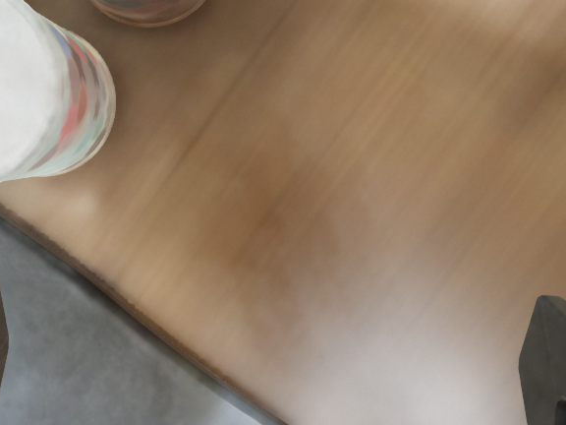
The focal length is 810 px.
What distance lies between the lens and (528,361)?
0.391 feet

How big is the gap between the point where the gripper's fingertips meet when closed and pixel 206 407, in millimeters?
224

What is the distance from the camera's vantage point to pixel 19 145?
233 millimetres

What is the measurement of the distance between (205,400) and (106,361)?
4.3cm

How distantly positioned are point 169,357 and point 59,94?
13.6 centimetres

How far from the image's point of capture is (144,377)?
0.330 meters

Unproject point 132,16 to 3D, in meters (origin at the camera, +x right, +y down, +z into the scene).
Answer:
(-0.058, -0.075, 0.309)

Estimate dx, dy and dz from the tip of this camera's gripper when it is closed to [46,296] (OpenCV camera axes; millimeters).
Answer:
(-93, 19, 207)

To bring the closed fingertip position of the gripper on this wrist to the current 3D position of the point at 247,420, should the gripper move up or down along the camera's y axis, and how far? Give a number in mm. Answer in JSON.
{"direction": "down", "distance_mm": 70}

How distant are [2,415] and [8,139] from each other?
145 mm

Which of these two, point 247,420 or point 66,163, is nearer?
point 66,163

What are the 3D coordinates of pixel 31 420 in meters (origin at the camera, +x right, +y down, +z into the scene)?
(-0.103, 0.085, 0.329)

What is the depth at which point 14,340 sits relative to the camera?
326 mm

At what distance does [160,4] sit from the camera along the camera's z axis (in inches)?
11.47

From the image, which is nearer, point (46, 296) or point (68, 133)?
point (68, 133)

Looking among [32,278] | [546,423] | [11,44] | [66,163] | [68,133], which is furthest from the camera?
[32,278]

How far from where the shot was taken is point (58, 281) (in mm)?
326

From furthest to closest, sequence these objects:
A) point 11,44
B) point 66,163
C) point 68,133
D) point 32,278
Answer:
point 32,278
point 66,163
point 68,133
point 11,44

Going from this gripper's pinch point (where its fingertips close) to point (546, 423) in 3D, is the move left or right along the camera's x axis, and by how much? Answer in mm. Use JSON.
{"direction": "right", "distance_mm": 38}

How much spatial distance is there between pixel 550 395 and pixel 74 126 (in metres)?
0.197

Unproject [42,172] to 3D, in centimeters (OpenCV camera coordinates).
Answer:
(-8.7, -1.4, 29.1)

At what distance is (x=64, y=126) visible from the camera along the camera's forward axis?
0.254 m

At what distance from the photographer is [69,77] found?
0.823 ft

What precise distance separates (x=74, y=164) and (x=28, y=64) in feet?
0.316

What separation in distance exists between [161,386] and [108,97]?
118mm

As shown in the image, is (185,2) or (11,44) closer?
(11,44)

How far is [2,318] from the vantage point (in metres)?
0.116
